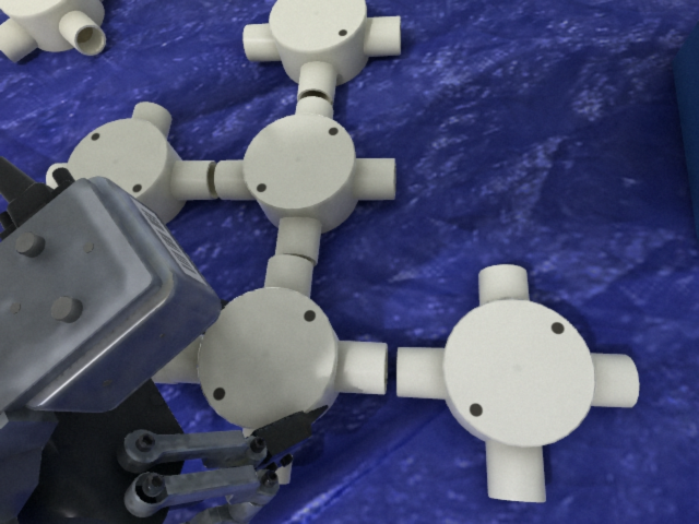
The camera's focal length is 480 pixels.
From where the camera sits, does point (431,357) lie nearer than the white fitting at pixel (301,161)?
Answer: Yes.
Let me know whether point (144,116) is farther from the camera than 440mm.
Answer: No.
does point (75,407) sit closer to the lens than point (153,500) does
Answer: Yes.
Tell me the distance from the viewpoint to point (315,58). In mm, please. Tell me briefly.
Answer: Roughly 311mm.
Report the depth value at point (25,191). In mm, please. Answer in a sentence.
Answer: It's 122mm away.
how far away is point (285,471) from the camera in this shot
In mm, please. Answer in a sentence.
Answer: It's about 216mm away.
